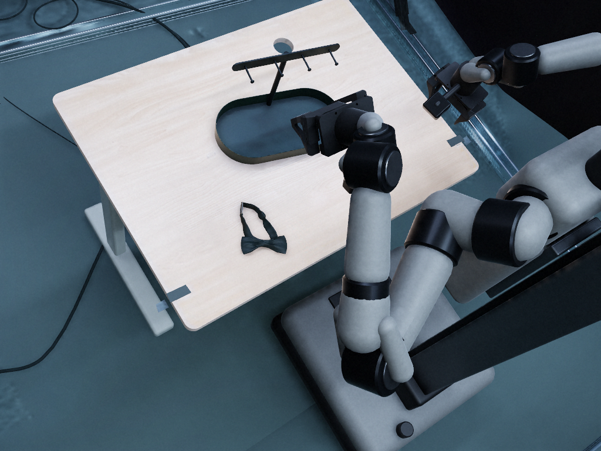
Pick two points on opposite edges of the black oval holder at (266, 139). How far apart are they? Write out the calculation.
Physical size ≈ 27.4 cm
Edge pixels: (217, 115), (331, 98)
Size in pixels = √((331 − 217)² + (115 − 98)²) = 115 px
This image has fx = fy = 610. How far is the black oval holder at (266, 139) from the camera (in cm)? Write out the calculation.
Distance from the camera = focal length × physical size ÷ size in pixels = 610 × 27.4 ÷ 115 = 145.3 cm
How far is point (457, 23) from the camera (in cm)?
255.8
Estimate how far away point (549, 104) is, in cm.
241.1
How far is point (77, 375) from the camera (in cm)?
167.8
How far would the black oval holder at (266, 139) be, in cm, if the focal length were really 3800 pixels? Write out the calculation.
Distance from the camera = focal length × physical size ÷ size in pixels = 3800 × 27.4 ÷ 115 = 905.4 cm
